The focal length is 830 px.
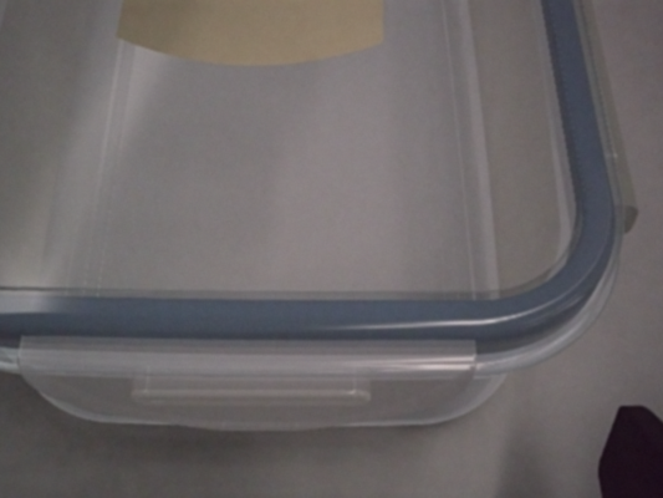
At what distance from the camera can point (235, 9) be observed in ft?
0.373

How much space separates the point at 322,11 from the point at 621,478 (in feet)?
0.238

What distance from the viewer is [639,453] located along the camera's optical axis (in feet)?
0.327

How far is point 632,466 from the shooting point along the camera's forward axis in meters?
0.102

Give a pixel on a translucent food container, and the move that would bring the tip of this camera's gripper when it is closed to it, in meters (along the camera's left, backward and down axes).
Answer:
(289, 400), offset (-0.003, 0.015, -0.008)

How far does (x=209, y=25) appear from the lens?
0.112 meters

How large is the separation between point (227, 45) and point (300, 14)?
11mm

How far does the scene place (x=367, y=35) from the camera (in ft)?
0.367

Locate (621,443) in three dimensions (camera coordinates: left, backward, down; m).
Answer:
(-0.037, -0.106, 0.025)

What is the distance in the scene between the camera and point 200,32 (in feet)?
0.366

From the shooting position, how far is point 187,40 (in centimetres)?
11.1

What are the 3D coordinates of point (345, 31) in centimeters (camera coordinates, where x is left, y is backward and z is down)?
(-0.2, -11.2, -2.9)

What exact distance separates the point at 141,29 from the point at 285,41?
0.020 m

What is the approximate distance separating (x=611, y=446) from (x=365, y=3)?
0.068 meters

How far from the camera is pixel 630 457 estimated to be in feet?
0.338
